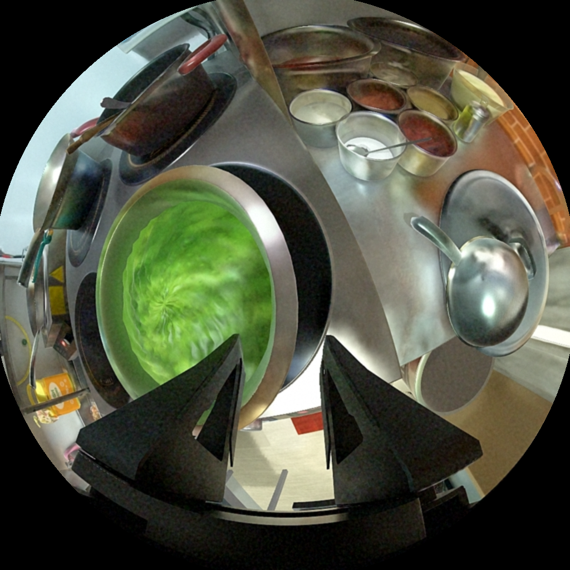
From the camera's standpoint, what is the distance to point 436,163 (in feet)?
0.760

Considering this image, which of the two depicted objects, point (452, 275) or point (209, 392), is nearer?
point (209, 392)

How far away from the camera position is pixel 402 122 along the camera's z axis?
246mm

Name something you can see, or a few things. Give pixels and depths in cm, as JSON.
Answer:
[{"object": "teal handled pot", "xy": [66, 216], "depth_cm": 23.7}, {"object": "upturned metal utensil", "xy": [475, 275], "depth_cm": 20.8}, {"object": "red handled saucepan", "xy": [181, 83], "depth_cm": 14.9}]

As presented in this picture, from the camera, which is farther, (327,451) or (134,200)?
(134,200)

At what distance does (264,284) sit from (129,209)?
0.144 m

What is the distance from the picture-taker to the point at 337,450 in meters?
0.061

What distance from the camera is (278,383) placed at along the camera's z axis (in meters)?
0.099

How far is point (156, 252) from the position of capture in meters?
0.146

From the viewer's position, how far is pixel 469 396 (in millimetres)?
487

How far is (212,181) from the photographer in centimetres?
11.1

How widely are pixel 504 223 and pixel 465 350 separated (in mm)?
754

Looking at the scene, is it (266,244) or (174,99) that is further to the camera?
(174,99)

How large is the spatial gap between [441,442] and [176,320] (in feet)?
0.512

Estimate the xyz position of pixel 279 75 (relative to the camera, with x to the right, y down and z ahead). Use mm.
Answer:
(-11, -396, 234)

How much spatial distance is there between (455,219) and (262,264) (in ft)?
1.184

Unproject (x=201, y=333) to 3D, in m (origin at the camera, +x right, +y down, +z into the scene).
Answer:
(-0.058, 0.033, 0.130)

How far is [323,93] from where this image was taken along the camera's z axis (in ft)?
0.872
